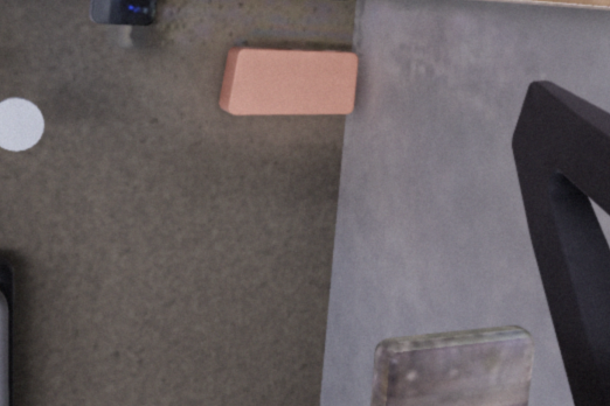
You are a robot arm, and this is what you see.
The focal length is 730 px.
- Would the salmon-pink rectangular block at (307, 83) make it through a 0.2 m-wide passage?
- Yes
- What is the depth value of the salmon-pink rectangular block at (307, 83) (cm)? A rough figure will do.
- 114 cm
